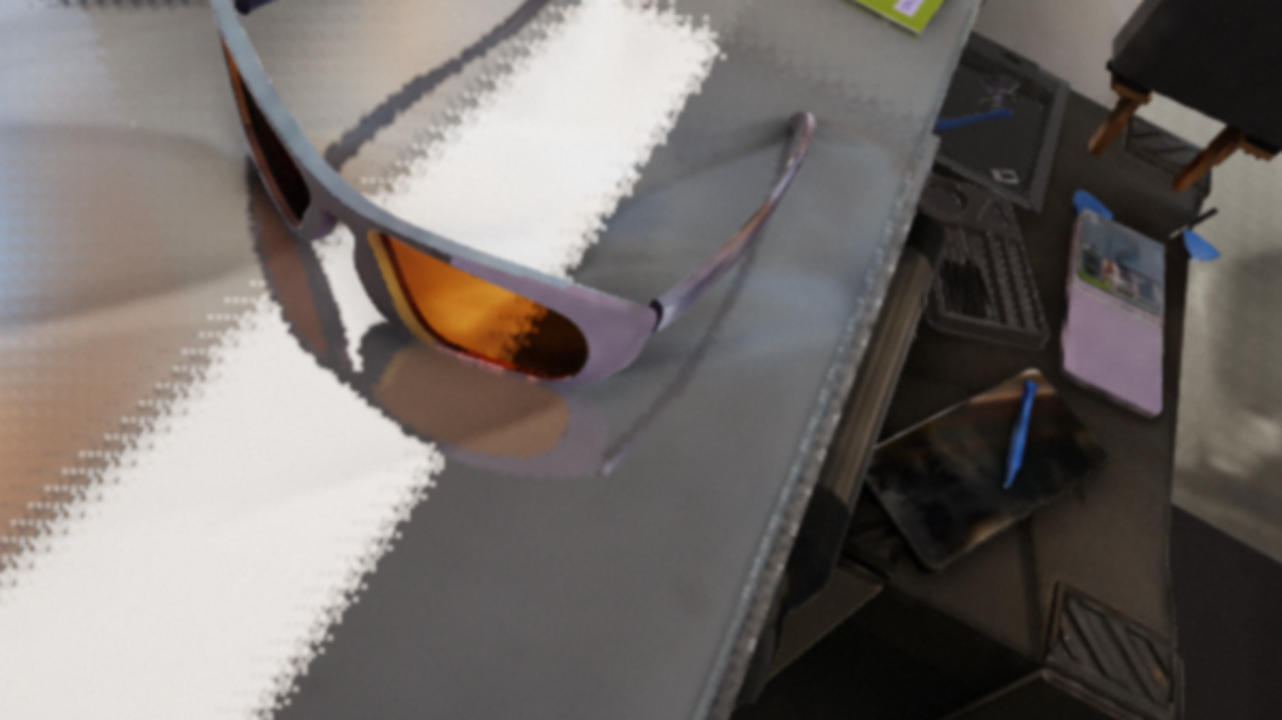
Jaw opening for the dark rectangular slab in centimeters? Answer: 7.6 centimetres
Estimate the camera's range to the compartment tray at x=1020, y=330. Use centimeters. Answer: 62.5 centimetres
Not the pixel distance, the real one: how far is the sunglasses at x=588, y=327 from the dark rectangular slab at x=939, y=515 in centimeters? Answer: 36.6 centimetres
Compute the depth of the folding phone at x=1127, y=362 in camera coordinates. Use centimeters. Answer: 64.1 centimetres
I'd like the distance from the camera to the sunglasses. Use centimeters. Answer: 21.5 centimetres
